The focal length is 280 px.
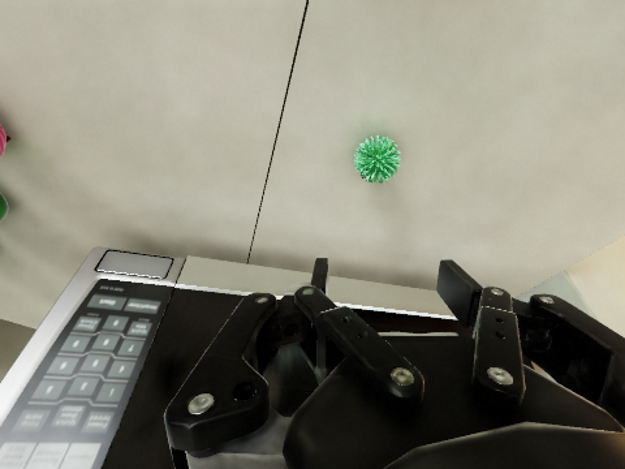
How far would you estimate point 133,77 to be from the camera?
0.216 metres

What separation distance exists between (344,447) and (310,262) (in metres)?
0.325

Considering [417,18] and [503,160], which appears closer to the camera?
[417,18]

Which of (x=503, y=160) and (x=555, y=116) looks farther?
(x=503, y=160)

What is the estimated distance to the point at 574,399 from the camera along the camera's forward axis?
0.217ft

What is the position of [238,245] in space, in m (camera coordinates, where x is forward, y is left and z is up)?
(0.362, 0.088, -0.014)

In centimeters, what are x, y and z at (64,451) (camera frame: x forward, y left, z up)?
(21.8, 17.2, -15.3)

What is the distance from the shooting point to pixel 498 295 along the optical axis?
11.1 cm

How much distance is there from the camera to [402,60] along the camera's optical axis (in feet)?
0.625

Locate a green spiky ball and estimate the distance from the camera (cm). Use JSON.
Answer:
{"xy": [380, 162], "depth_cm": 22.1}

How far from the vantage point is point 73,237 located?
0.363 metres

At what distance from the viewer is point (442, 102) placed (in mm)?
210

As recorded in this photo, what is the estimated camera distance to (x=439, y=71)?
193mm

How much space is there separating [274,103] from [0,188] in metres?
0.289

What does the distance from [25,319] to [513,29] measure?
78.7 cm

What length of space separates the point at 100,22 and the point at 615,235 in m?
0.552

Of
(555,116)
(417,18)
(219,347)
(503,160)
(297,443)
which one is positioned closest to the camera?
(297,443)

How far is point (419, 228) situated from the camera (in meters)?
0.323
